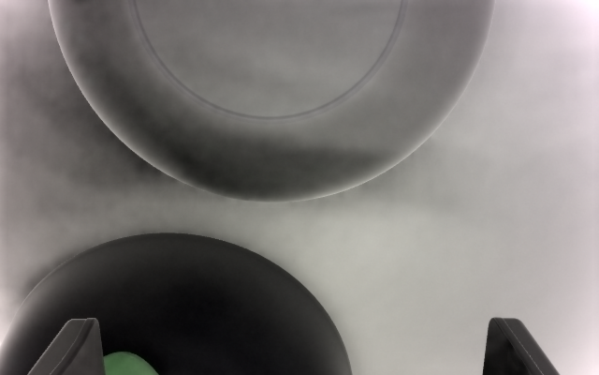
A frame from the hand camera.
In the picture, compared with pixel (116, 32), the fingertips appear lower.
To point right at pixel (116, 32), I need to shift 5 cm to the left and 7 cm up.
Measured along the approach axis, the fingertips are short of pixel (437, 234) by 12 cm.
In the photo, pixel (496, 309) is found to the right of the gripper.
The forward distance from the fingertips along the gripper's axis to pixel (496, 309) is 12 cm.
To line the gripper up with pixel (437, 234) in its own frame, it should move 6 cm to the right and 3 cm down.
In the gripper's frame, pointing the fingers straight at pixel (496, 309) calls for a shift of 9 cm to the right and 6 cm down.
